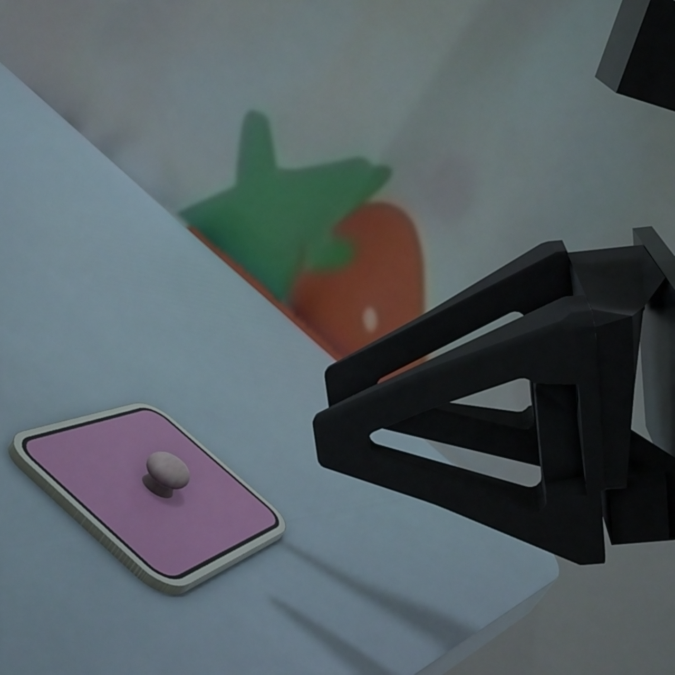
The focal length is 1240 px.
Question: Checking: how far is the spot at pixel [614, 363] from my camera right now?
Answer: 0.300 meters

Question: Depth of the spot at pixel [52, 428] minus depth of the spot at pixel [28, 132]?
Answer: -0.221 meters

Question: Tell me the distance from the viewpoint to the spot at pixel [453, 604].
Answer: 0.412 meters

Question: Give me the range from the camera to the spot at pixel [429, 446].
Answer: 0.528 meters

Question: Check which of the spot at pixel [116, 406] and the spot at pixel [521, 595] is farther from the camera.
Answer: the spot at pixel [521, 595]

